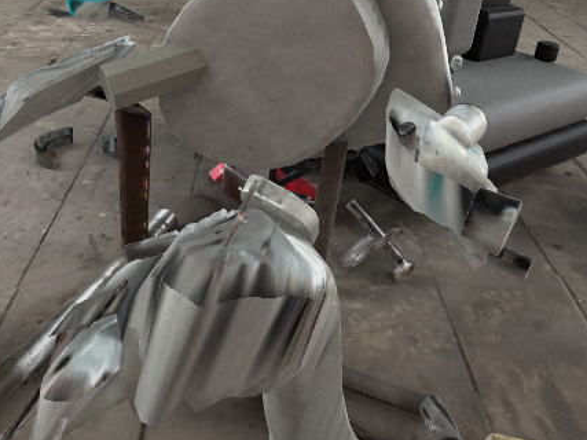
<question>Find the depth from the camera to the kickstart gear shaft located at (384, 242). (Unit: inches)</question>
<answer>36.3 in</answer>
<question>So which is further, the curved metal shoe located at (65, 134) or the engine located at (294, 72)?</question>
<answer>the curved metal shoe</answer>
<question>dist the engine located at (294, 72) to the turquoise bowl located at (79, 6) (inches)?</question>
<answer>59.1 in</answer>
